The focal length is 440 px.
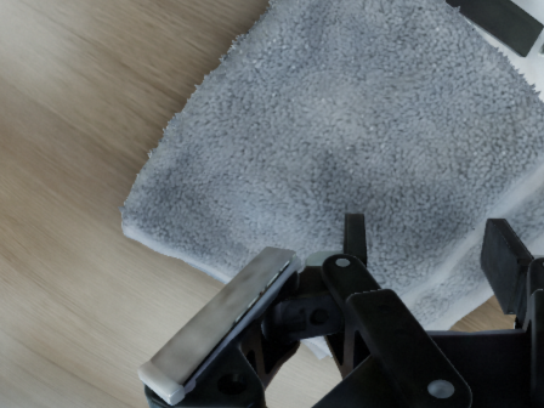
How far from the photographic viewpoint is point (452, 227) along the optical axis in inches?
6.99

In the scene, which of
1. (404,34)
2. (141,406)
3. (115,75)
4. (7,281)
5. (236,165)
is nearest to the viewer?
(404,34)

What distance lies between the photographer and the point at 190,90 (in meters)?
0.205

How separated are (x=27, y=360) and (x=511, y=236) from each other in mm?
354

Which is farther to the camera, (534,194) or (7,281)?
(7,281)

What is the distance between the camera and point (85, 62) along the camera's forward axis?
0.208 metres

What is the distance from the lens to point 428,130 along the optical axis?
0.574ft

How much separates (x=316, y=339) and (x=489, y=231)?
114 mm

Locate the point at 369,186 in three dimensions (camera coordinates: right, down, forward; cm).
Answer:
(4.2, -0.8, 18.5)

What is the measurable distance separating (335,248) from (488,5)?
0.723 meters

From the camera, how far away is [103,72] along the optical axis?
0.684ft

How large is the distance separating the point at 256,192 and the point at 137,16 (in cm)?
10.5

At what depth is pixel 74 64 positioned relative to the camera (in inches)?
8.26

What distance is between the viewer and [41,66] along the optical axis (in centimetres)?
21.3

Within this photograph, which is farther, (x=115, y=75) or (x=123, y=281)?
(x=123, y=281)

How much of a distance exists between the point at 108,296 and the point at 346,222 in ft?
0.583

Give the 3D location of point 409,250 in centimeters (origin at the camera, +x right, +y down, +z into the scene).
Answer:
(6.0, 2.1, 18.5)

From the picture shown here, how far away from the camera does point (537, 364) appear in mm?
71

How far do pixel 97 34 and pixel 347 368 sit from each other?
0.194m

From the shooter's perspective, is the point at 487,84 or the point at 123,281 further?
the point at 123,281

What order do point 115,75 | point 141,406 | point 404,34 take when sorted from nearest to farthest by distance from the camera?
point 404,34 < point 115,75 < point 141,406

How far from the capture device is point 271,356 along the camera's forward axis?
0.389 ft

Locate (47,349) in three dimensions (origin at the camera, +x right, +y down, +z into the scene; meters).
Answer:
(-0.175, 0.109, 0.295)
